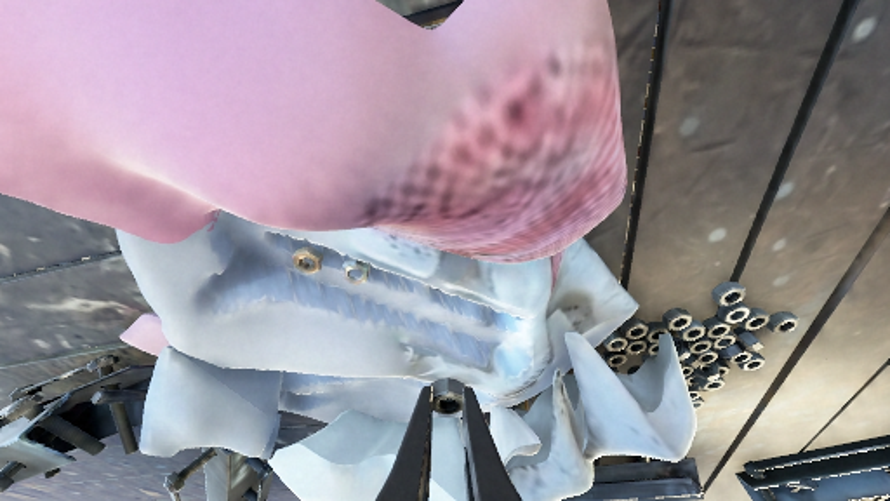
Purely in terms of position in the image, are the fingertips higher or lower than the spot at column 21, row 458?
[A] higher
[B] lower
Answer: [A]
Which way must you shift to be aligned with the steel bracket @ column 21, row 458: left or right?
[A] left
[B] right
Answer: [A]
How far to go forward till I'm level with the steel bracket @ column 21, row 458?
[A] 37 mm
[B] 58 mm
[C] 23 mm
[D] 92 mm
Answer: [C]
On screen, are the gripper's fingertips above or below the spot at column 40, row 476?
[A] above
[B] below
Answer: [A]
